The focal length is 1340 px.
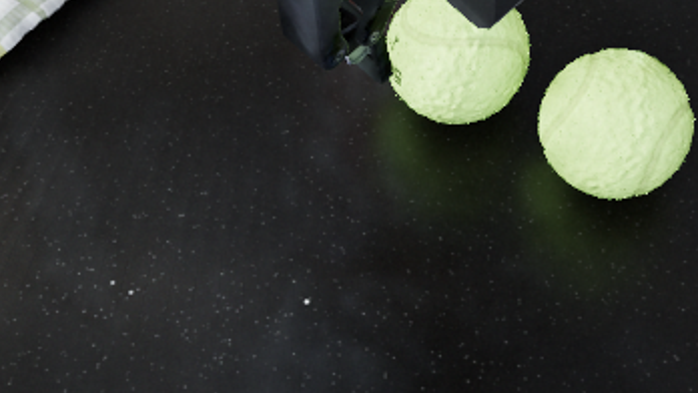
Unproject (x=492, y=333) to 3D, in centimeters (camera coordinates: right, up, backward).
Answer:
(6.3, -6.1, -60.4)

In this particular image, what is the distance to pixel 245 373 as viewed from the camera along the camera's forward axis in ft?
1.945

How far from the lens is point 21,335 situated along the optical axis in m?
0.602

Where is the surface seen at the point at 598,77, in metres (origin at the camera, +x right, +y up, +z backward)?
(0.110, 0.053, -0.598)

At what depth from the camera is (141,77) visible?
0.680m

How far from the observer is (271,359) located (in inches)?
23.48

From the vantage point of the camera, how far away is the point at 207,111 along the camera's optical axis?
0.669 metres

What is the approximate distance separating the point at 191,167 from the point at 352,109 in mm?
85

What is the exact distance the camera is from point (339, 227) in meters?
0.633

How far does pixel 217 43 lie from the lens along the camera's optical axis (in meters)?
0.692

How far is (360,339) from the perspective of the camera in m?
0.602

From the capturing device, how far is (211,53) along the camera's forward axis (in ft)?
2.258

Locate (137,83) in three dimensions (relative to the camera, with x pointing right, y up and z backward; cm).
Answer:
(-10.8, 5.8, -67.8)
